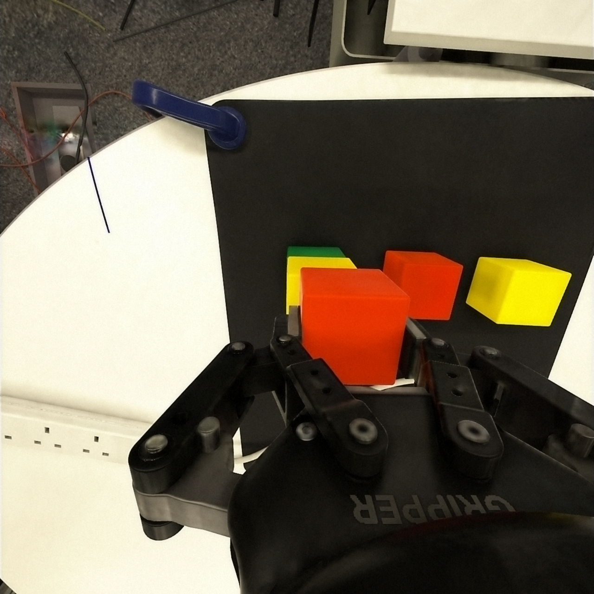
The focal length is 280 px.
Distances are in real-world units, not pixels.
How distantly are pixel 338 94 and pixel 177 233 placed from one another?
0.608 feet

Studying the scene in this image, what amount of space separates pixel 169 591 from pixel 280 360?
0.657 m

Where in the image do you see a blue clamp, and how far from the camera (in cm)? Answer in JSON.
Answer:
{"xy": [220, 125], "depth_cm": 21.3}

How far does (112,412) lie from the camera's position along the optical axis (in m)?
0.347

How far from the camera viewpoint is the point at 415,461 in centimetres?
6.8

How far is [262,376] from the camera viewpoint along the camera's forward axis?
11.2cm

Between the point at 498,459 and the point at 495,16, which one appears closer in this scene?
the point at 498,459

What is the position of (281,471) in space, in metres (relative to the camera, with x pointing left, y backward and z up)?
(0.003, -0.065, -0.040)

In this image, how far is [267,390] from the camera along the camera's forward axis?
0.378 ft

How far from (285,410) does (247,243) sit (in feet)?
0.645

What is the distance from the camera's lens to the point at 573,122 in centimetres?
24.0

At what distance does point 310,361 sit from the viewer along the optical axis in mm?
94

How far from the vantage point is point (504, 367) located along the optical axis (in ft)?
0.342

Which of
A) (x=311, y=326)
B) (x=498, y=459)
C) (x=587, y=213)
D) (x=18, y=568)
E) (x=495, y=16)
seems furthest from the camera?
(x=18, y=568)

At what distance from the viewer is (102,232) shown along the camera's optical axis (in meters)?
0.269

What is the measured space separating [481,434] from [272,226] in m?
0.234

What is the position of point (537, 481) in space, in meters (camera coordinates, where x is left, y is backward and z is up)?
(-0.054, -0.064, -0.041)

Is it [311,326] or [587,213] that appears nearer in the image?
[311,326]

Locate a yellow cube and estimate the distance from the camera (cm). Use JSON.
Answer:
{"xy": [521, 282], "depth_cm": 23.7}
